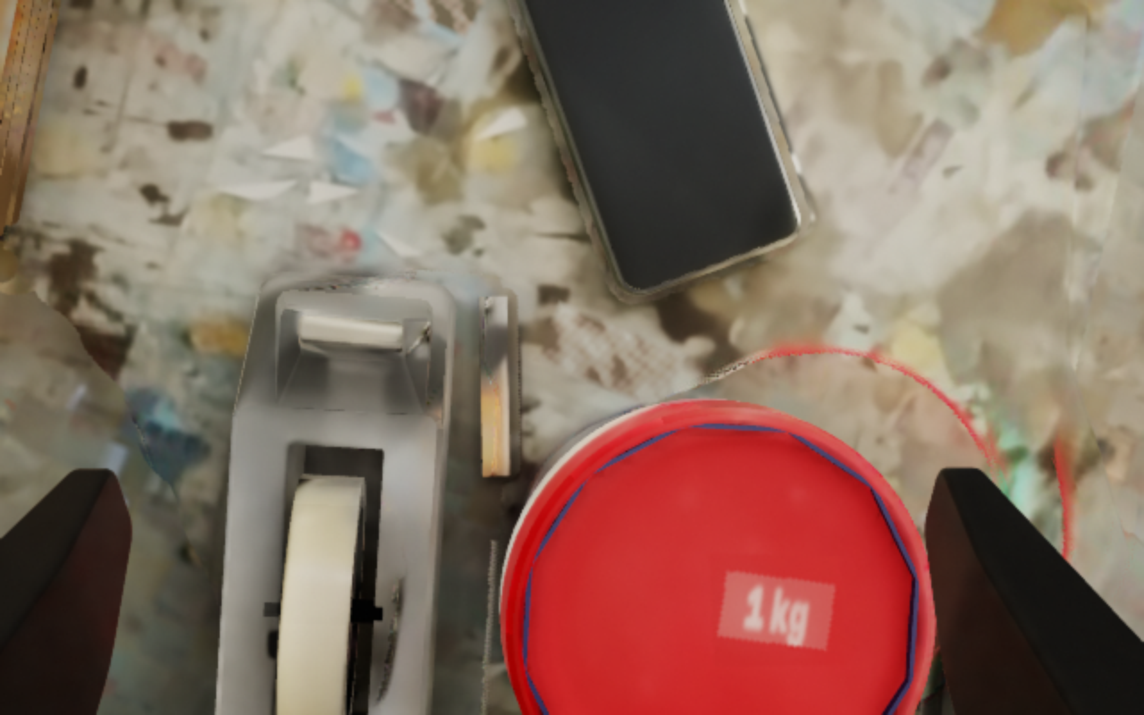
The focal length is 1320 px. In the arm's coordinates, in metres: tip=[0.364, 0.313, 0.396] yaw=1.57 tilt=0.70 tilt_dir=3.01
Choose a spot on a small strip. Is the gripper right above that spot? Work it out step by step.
Small strip: at (496, 426)
Going straight down, the gripper lands at: (456, 360)
Offset right in the picture ≈ 0.014 m
Offset up in the picture ≈ -0.024 m
Picture right, in the arm's axes = (cos(yaw), sin(yaw)) = (cos(1.57), sin(1.57)) = (0.001, 1.000)
Picture up, in the arm's axes = (-sin(yaw), cos(yaw)) = (-1.000, 0.001)
Move = offset right · picture right + offset up · picture up = 0.014 · (0.001, 1.000) + (-0.024) · (-1.000, 0.001) = (0.024, 0.014) m
New position = tip + move = (0.364, 0.313) + (0.024, 0.014) = (0.388, 0.327) m
Distance to move = √(0.024² + 0.014²) = 0.028 m
Lined up (within 0.02 m)? 0.028 ≥ 0.02, so no
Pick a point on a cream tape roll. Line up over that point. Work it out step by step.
Cream tape roll: at (311, 635)
Going straight down, the gripper lands at: (456, 360)
Offset right in the picture ≈ -0.045 m
Offset up in the picture ≈ -0.076 m
Picture right, in the arm's axes = (cos(yaw), sin(yaw)) = (cos(1.57), sin(1.57)) = (0.001, 1.000)
Picture up, in the arm's axes = (-sin(yaw), cos(yaw)) = (-1.000, 0.001)
Move = offset right · picture right + offset up · picture up = -0.045 · (0.001, 1.000) + (-0.076) · (-1.000, 0.001) = (0.076, -0.045) m
New position = tip + move = (0.364, 0.313) + (0.076, -0.045) = (0.440, 0.268) m
Distance to move = √(0.076² + (-0.045)²) = 0.088 m
Lined up before the move (within 0.02 m)? 0.088 ≥ 0.02, so no
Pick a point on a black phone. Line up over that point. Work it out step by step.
Black phone: at (689, 113)
Going straight down, the gripper lands at: (456, 360)
Offset right in the picture ≈ 0.087 m
Offset up in the picture ≈ 0.093 m
Picture right, in the arm's axes = (cos(yaw), sin(yaw)) = (cos(1.57), sin(1.57)) = (0.001, 1.000)
Picture up, in the arm's axes = (-sin(yaw), cos(yaw)) = (-1.000, 0.001)
Move = offset right · picture right + offset up · picture up = 0.087 · (0.001, 1.000) + 0.093 · (-1.000, 0.001) = (-0.093, 0.087) m
New position = tip + move = (0.364, 0.313) + (-0.093, 0.087) = (0.271, 0.400) m
Distance to move = √((-0.093)² + 0.087²) = 0.127 m
Lined up before the move (within 0.02 m)? 0.127 ≥ 0.02, so no
